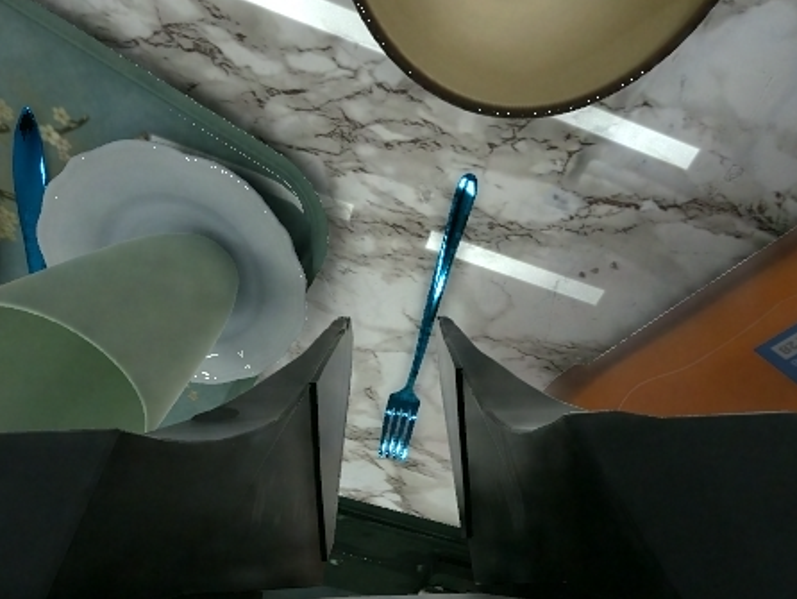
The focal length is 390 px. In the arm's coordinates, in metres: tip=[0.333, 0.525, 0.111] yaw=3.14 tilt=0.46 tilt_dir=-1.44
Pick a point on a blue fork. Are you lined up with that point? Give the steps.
Blue fork: at (463, 192)
Spot straight below the gripper: (409, 223)
Offset right in the picture: about 0.031 m
Offset up in the picture: about 0.019 m
Picture right, in the arm's axes = (cos(yaw), sin(yaw)) = (cos(3.14), sin(3.14)) = (-1.000, 0.002)
Picture up, in the arm's axes = (-sin(yaw), cos(yaw)) = (-0.002, -1.000)
Move = offset right * picture right + offset up * picture up = 0.031 * (-1.000, 0.002) + 0.019 * (-0.002, -1.000) = (-0.031, -0.019) m
Goal = tip + move = (0.333, 0.525) + (-0.031, -0.019) = (0.302, 0.506) m
Length of the move = sqrt((-0.031)^2 + (-0.019)^2) = 0.036 m
Lined up (within 0.02 m)? 0.036 >= 0.02, so no
